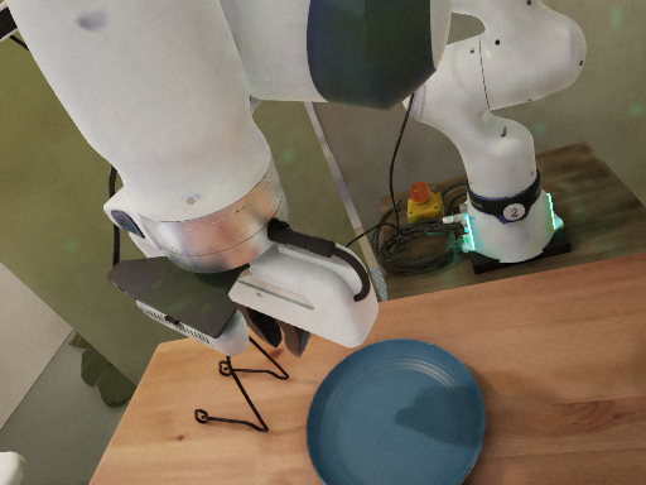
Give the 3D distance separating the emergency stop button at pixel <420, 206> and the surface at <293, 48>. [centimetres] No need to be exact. 74 centimetres.
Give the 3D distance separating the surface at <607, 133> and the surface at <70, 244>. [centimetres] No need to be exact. 140 centimetres.
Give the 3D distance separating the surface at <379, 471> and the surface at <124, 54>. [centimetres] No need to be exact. 43 centimetres.
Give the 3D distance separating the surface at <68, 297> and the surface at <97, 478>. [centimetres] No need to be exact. 68 centimetres.
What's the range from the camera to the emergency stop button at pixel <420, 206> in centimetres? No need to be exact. 92 centimetres.
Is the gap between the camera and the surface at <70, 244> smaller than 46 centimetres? No.
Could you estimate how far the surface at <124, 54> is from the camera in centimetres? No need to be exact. 16 centimetres.
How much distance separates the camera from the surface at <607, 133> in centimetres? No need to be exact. 108 centimetres.
